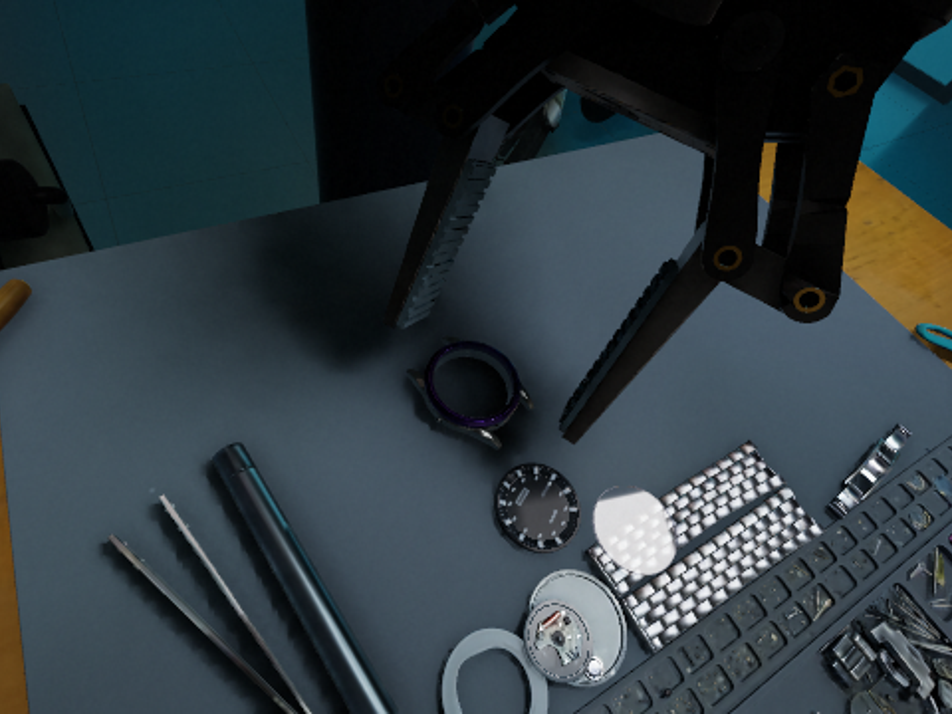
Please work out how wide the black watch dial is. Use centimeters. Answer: Close to 3.3 centimeters.
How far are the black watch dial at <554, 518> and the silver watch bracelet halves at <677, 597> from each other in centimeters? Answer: Somewhere around 4.7 centimeters.
